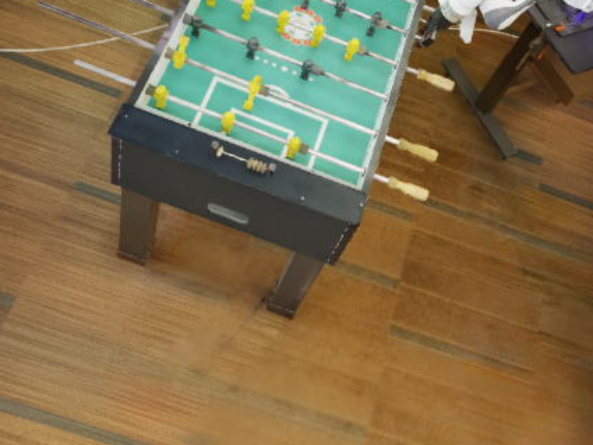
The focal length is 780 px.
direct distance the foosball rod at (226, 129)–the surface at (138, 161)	27 centimeters
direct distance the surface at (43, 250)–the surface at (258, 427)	100 centimeters
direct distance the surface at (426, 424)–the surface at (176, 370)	93 centimeters
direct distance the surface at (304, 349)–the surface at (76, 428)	83 centimeters
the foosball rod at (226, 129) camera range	232 centimeters
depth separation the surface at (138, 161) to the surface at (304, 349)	64 centimeters
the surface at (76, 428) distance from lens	260 centimeters
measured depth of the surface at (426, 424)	285 centimeters
